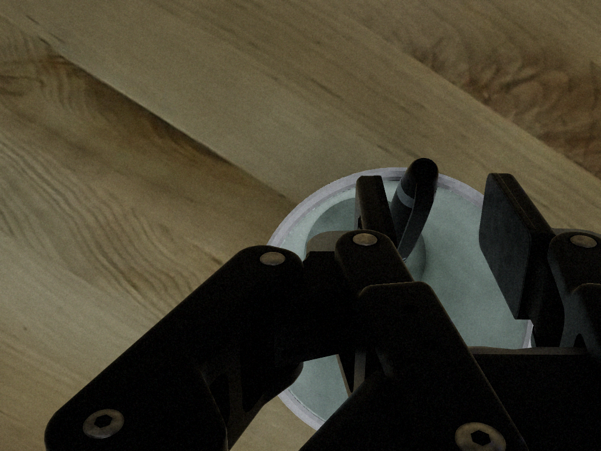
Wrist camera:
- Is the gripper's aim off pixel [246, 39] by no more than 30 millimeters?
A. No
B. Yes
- A
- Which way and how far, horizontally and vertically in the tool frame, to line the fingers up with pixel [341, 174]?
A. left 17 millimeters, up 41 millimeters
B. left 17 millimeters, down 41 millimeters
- B
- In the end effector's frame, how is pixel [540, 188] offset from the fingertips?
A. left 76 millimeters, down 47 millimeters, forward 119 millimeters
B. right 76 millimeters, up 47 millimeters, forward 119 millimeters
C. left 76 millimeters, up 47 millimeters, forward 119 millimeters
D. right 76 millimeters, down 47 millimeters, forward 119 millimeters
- D
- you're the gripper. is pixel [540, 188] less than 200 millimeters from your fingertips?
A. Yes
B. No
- A
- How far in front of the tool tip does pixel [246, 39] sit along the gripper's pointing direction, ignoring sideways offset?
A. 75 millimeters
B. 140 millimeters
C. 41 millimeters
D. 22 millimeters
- B
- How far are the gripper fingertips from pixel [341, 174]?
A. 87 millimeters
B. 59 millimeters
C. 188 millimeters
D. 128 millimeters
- D
